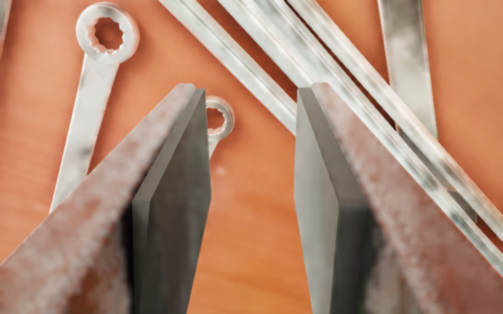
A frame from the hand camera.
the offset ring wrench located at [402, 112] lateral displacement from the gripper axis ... Right by 0.043 m
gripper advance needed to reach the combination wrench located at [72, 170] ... 0.035 m
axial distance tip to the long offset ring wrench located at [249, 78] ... 0.023 m
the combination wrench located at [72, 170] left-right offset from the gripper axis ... Left by 0.063 m
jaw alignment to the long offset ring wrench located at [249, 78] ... Left by 0.001 m and up by 0.011 m
